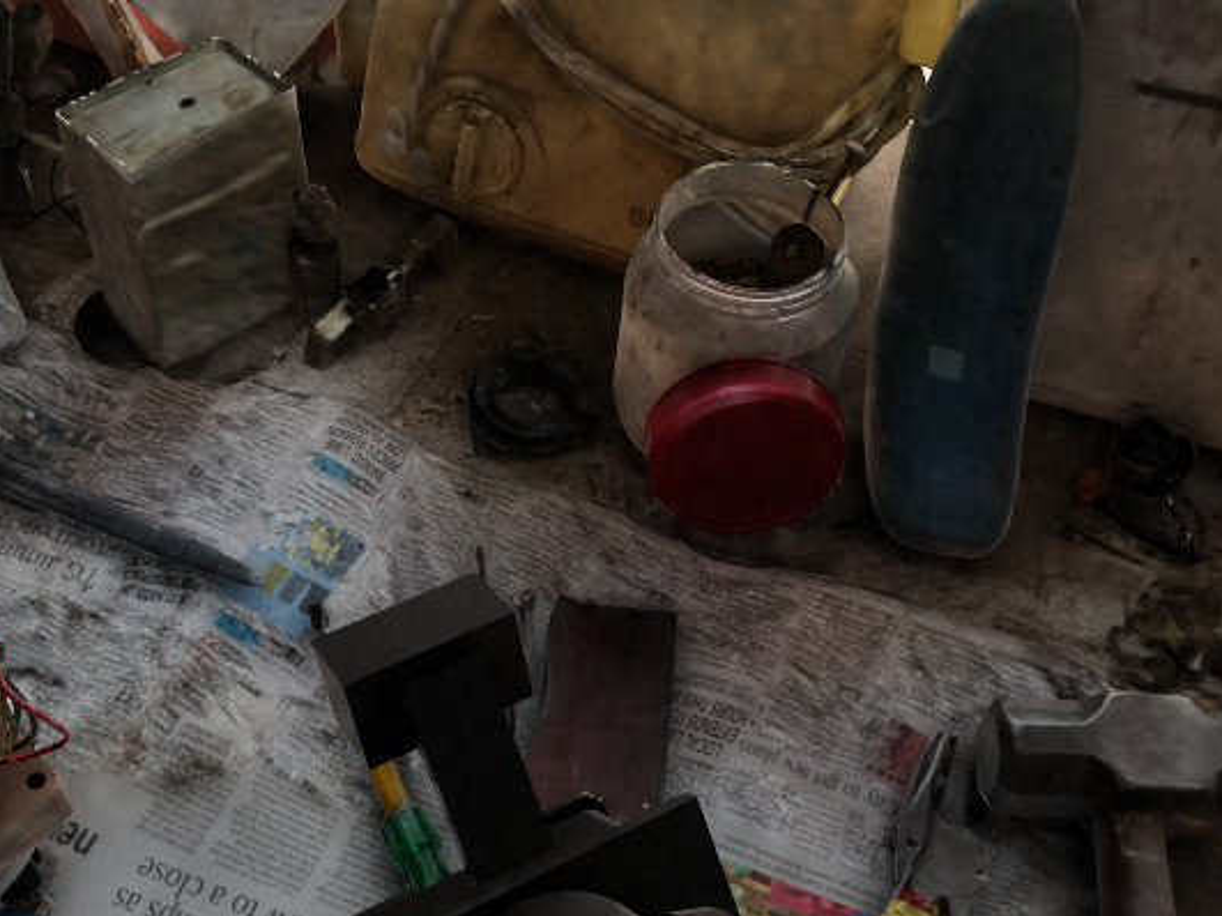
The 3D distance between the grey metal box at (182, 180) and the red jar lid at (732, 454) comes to 240 mm.
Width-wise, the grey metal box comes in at 97 mm.
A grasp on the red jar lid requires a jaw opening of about 74 mm.
